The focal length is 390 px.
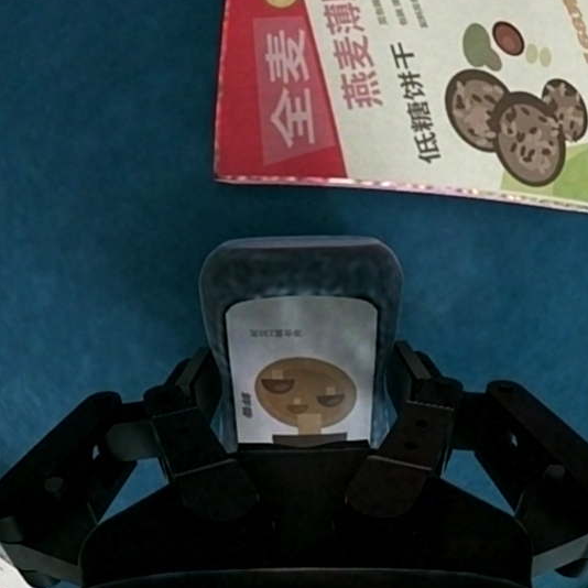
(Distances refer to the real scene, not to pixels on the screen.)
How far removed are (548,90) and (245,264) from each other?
0.129 metres

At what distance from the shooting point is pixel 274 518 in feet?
0.208

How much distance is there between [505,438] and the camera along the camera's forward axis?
0.098 m

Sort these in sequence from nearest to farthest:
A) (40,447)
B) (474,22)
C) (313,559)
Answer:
(313,559) < (40,447) < (474,22)

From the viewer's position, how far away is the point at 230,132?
11.9 centimetres

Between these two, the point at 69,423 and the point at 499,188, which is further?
the point at 499,188

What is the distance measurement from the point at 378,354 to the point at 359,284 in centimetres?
2.5

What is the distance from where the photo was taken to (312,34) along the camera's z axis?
110 mm

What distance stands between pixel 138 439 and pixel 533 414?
0.362ft

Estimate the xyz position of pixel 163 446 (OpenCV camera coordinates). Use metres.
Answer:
(-0.028, 0.032, 0.076)

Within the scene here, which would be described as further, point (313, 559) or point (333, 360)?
point (333, 360)

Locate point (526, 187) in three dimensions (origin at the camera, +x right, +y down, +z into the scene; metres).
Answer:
(0.084, -0.038, 0.120)

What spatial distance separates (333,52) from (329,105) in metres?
0.019

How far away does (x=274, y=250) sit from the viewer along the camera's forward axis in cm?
11.7

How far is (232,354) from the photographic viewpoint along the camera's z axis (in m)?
0.123

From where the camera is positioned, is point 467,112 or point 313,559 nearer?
point 313,559

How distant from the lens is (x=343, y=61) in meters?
0.112

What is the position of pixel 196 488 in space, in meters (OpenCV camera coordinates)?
(-0.017, 0.033, 0.060)

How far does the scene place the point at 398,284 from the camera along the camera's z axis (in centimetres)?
12.2

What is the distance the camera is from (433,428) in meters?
0.078

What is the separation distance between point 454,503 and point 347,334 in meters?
0.064

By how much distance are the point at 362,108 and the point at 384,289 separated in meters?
0.059

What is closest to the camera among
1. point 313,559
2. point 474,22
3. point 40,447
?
point 313,559
